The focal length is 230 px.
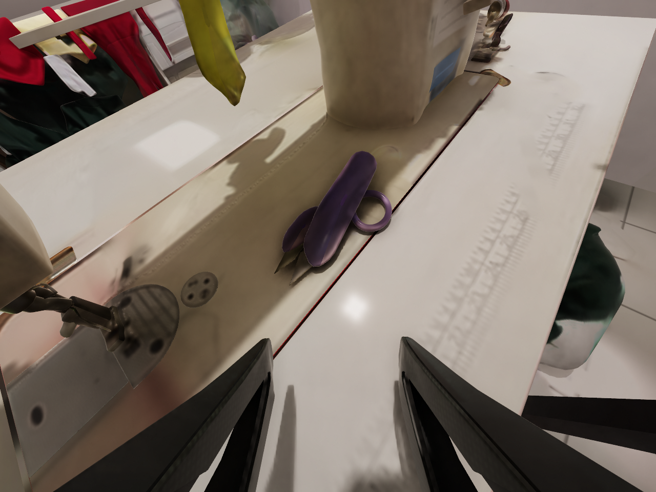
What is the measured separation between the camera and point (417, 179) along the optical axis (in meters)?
0.193

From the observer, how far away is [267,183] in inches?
8.39

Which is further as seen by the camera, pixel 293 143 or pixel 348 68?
pixel 293 143

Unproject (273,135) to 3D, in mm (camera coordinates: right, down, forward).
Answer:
(-61, -123, 255)

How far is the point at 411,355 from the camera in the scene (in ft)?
0.250

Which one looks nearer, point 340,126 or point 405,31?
point 405,31

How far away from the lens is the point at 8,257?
0.083m

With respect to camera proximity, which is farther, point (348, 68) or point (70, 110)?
point (70, 110)

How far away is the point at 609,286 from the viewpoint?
0.685 metres

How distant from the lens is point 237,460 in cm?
6.8

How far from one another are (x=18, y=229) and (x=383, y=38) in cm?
24.0

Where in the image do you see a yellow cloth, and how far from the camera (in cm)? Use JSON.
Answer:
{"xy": [199, 23], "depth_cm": 12.6}

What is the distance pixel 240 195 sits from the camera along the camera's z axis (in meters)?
0.209

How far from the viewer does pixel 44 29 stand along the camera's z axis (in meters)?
0.784

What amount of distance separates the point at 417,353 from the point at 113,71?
164.8 centimetres

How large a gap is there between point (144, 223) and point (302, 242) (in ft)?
0.501

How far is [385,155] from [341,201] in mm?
83

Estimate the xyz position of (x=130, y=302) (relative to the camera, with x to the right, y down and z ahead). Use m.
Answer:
(-0.141, 0.040, 0.163)

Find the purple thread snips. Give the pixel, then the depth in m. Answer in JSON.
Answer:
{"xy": [318, 223], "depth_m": 0.162}
